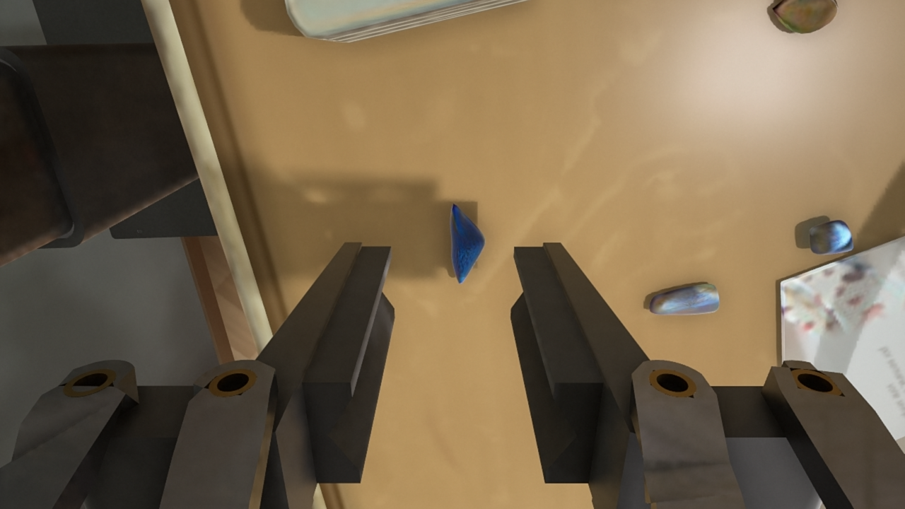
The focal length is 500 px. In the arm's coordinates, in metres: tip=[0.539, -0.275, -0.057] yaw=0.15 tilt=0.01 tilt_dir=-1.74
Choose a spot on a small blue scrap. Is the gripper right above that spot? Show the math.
Small blue scrap: pixel (467, 254)
Spot straight below the gripper: (452, 242)
Offset right in the picture: about 0.005 m
Offset up in the picture: about -0.003 m
Picture right, in the arm's axes = (cos(yaw), sin(yaw)) = (cos(0.15), sin(0.15)) = (0.989, 0.149)
Picture up, in the arm's axes = (-sin(yaw), cos(yaw)) = (-0.149, 0.989)
Move = offset right * picture right + offset up * picture up = 0.005 * (0.989, 0.149) + (-0.003) * (-0.149, 0.989) = (0.005, -0.002) m
Target = tip + move = (0.539, -0.275) + (0.005, -0.002) = (0.544, -0.277) m
Distance to move = sqrt(0.005^2 + (-0.002)^2) = 0.005 m
Lined up (within 0.02 m)? 0.005 < 0.02, so yes
